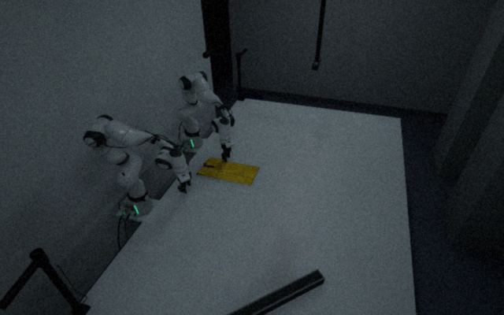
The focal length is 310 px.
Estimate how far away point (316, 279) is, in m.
1.56
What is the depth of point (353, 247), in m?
1.77
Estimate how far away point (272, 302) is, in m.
1.48
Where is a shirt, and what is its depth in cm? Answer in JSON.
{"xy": [237, 172], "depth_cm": 229.6}
